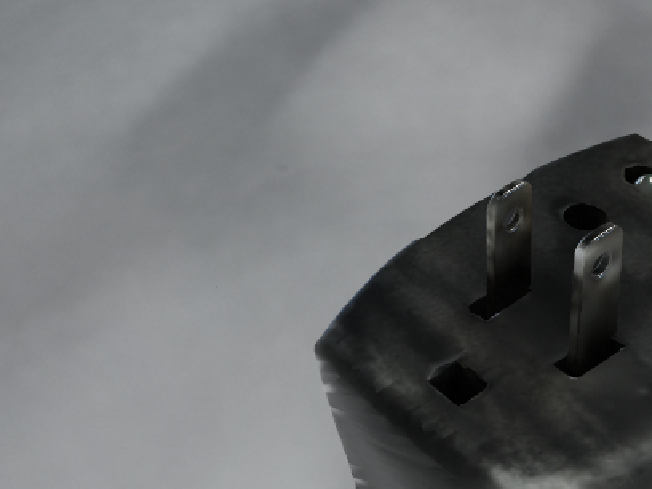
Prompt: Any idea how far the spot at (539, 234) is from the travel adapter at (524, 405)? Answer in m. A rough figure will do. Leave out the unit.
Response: 0.03

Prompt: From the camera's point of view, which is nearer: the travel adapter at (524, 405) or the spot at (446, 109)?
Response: travel adapter at (524, 405)

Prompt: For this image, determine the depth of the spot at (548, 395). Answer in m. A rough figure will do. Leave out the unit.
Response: 0.13

